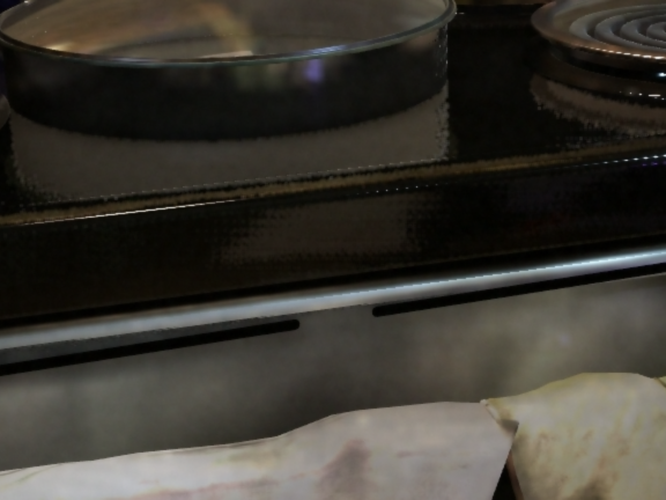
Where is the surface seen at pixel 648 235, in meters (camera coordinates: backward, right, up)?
(-0.566, 0.116, 0.005)

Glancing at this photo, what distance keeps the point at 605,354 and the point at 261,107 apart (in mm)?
163

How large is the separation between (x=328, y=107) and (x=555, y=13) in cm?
17.5

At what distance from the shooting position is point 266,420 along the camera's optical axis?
0.546 m

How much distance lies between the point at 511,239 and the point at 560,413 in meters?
0.076

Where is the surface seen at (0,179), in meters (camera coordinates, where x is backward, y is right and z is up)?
(-0.569, -0.122, 0.026)

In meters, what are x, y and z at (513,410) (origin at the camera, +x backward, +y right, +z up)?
(-0.499, 0.058, -0.052)

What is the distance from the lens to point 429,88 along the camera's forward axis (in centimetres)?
65.7

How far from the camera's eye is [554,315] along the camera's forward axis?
1.849 feet

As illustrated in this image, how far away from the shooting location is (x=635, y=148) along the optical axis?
561 mm

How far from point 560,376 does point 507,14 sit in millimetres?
301

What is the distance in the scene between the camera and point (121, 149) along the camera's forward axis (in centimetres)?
60.1

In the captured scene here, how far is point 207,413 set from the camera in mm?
539

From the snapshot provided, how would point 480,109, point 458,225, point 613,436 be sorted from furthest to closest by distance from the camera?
point 480,109 > point 458,225 > point 613,436

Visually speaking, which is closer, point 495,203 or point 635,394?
point 635,394

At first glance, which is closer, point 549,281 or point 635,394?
point 635,394

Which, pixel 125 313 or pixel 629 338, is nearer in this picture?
pixel 125 313

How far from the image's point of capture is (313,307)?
538 millimetres

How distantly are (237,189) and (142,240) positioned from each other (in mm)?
38

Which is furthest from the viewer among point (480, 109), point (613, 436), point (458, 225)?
point (480, 109)

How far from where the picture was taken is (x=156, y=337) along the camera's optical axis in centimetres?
52.5

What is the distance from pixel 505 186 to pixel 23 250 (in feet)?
0.550

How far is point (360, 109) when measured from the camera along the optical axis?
624mm
